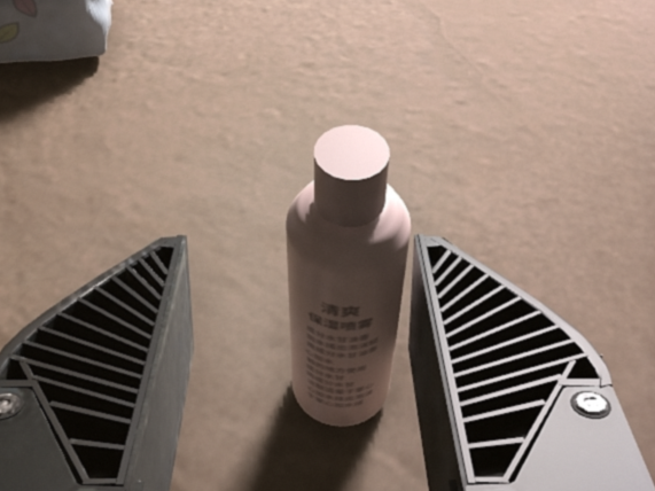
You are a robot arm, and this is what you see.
Out of the spot at pixel <615, 314> and the small pink bottle seen at <345, 199>, closest to the camera is the small pink bottle seen at <345, 199>.
In this image, the depth of the spot at pixel <455, 285> is roughly 0.15 metres.
The real-world distance between the spot at pixel <644, 209> and the small pink bottle seen at <345, 199> is approximately 0.12 metres.
The nearer to the camera, of the spot at pixel <508, 168> and the spot at pixel <355, 133>, is the spot at pixel <355, 133>.
From the viewpoint of this photo, the spot at pixel <67, 473> is 0.11 metres away.
Measured from the camera, the spot at pixel <644, 209> is 0.23 metres away.
Seen from the camera, the spot at pixel <462, 194> lies at a depth of 0.23 metres.
The actual distance between the spot at pixel <355, 133> and the spot at pixel <67, 473> is close to 0.06 metres.
